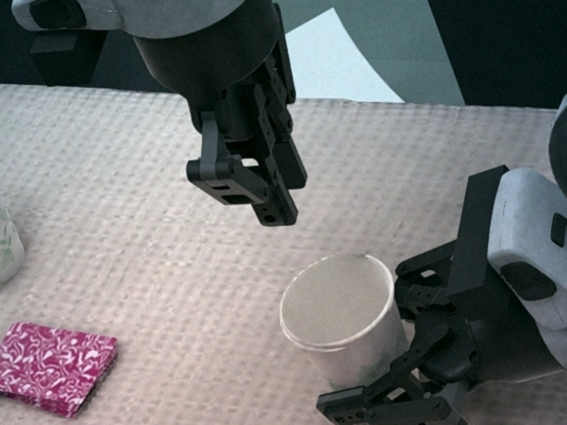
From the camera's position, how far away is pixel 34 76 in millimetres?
1985

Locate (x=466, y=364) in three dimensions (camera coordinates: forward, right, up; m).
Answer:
(1.322, 0.107, -0.089)

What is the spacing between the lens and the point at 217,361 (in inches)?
58.67

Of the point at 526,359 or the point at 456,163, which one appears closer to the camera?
the point at 526,359

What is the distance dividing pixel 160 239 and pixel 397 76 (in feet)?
3.60

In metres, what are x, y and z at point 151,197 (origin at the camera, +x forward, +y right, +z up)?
(1.620, -0.095, 0.010)

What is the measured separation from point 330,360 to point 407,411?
0.193 feet

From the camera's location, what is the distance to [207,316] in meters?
1.52

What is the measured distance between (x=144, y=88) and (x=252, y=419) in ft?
2.11

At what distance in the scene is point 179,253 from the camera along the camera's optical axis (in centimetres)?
157.1

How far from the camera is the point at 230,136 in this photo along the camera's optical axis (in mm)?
1213

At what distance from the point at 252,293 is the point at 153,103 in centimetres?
22.9

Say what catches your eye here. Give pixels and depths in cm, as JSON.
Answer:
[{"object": "magenta card", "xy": [24, 401], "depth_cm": 151.6}, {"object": "white paper cup", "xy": [324, 376], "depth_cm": 138.1}, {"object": "magenta cards", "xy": [22, 364], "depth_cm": 153.4}]

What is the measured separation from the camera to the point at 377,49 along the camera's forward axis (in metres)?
2.69

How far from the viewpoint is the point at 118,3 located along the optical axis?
1.15m

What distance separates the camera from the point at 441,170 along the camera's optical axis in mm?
1546

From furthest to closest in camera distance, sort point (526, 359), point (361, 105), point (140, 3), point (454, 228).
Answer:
point (361, 105)
point (454, 228)
point (526, 359)
point (140, 3)

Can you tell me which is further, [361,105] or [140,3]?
[361,105]
